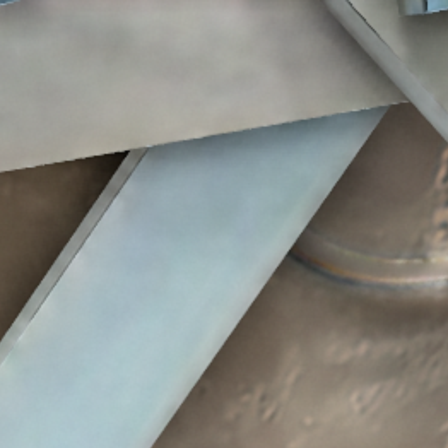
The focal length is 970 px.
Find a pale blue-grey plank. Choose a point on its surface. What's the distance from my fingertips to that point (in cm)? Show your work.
Where the fingertips would meet: pixel (196, 384), depth ≈ 8.7 cm
Pale blue-grey plank: pixel (36, 419), depth ≈ 26.8 cm
Forward = object depth − fingertip depth = 26.8 − 8.7 = 18.1 cm
Right of the fingertips ≈ -5.6 cm
Down from the fingertips ≈ 2.4 cm
Straight-line distance = √(forward² + right² + down²) = √(18.1² + (-5.6)² + 2.4²) = 19.1 cm
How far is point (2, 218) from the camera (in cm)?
26.7
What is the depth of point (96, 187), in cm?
26.8
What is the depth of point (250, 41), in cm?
21.9
